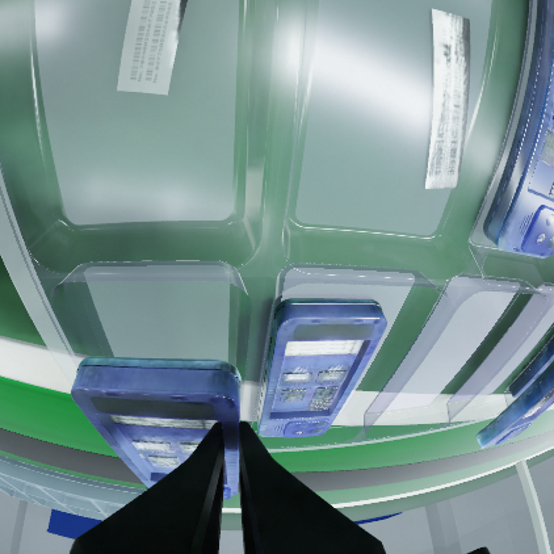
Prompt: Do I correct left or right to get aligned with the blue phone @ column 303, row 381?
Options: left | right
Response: right

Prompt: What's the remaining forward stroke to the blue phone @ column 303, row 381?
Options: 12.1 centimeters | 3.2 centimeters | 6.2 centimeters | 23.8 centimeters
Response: 6.2 centimeters

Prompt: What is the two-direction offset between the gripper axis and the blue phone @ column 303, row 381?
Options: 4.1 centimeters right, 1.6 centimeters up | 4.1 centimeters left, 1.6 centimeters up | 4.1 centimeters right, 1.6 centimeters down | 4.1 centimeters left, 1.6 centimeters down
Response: 4.1 centimeters right, 1.6 centimeters down

